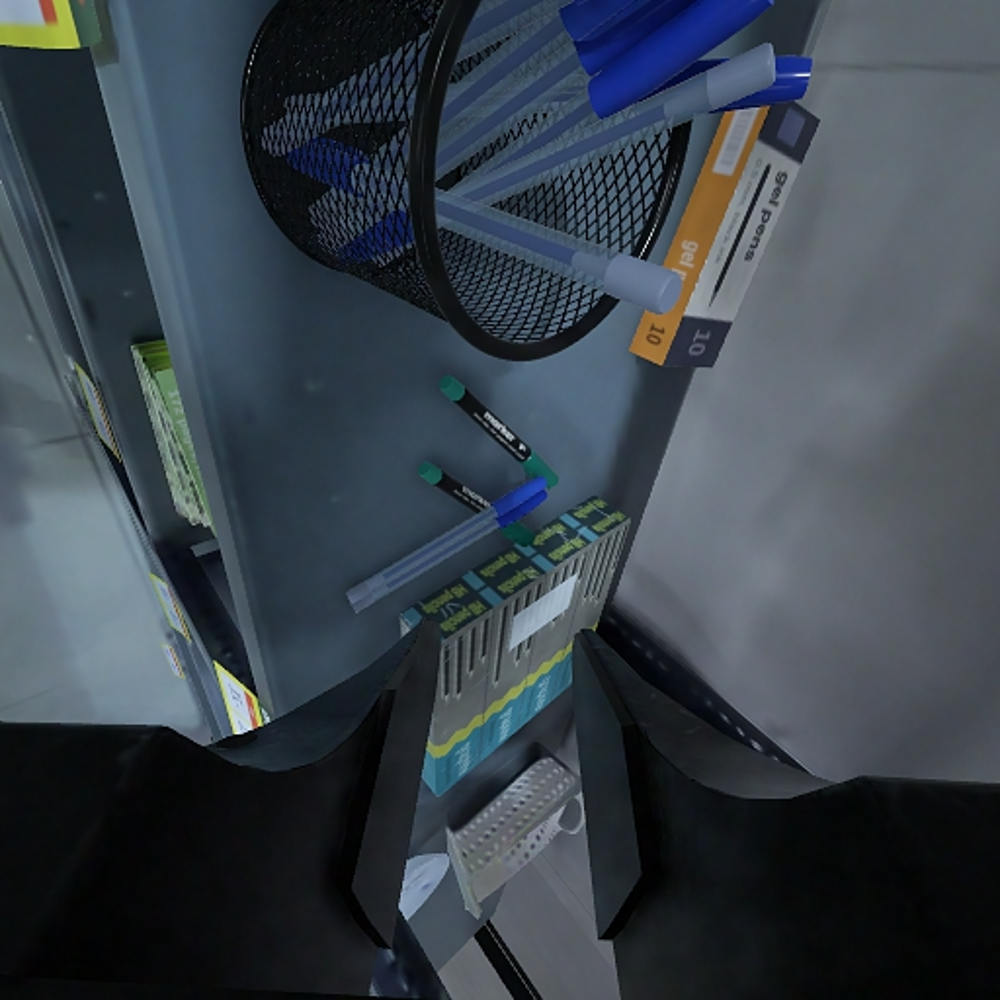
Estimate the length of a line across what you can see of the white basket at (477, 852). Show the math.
Physical size ≈ 18.8 cm
Edge pixels: (455, 870), (570, 769)
Size in the image = √((570 - 455)² + (870 - 769)²) = 153 px
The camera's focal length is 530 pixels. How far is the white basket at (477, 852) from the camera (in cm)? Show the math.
Depth = focal length · physical size / size in the image = 530 · 18.8 / 153 = 65.1 cm
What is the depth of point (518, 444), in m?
0.32
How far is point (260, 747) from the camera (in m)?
0.07
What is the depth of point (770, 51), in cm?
10.7
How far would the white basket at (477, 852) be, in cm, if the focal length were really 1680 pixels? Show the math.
Depth = focal length · physical size / size in the image = 1680 · 18.8 / 153 = 206.4 cm
